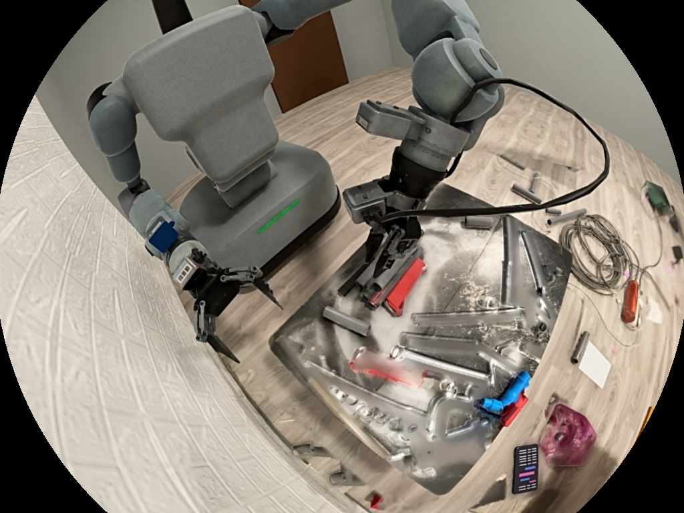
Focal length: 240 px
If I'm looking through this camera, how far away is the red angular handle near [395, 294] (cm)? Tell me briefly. Around 42.3 centimeters.
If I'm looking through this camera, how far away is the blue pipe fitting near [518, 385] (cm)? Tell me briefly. Around 26.8 centimeters.
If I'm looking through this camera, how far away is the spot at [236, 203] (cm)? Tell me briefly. Around 68.8 centimeters.
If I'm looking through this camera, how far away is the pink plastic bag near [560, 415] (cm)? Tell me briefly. Around 34.2 centimeters.
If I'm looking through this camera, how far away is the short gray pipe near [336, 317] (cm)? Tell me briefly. Around 42.1 centimeters.
